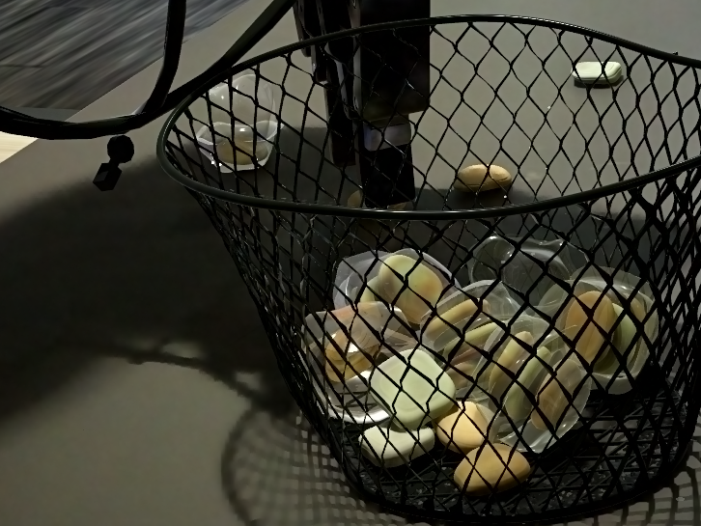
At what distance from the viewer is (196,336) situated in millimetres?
694

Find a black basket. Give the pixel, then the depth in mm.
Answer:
(540, 508), 547 mm

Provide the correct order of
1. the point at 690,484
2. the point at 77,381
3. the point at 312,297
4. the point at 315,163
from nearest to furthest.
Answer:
the point at 690,484
the point at 77,381
the point at 312,297
the point at 315,163

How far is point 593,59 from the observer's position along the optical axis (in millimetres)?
940

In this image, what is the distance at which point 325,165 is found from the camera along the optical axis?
2.770 feet

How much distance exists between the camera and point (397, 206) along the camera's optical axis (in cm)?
77.8

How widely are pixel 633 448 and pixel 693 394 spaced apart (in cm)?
3.0

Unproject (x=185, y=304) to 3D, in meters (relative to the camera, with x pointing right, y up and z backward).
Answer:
(-0.064, -0.016, -0.721)

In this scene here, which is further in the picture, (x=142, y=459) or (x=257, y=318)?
(x=257, y=318)

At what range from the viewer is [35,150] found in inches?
35.87

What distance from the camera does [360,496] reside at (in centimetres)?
57.4

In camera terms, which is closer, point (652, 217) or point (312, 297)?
point (652, 217)

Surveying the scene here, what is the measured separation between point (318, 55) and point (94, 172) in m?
0.15

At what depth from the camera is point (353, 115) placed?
735 millimetres

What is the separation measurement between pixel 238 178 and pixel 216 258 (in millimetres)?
136

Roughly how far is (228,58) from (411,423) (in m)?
0.15

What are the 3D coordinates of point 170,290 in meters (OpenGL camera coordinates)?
(-0.071, -0.011, -0.735)

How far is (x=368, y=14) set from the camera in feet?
2.25
